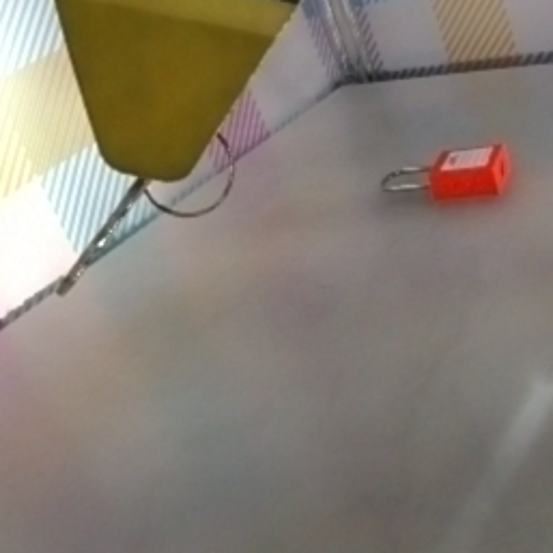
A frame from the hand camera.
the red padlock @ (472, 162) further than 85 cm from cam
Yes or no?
no
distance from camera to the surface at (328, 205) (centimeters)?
51.2 cm
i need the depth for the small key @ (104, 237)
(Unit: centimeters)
12.9 cm
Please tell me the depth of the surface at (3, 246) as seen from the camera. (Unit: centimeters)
54.5 cm
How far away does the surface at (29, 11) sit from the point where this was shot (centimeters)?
53.7 cm
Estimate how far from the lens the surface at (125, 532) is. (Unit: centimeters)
28.9 cm
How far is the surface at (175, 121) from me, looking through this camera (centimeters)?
10.5 cm
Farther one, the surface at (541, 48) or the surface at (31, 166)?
the surface at (541, 48)
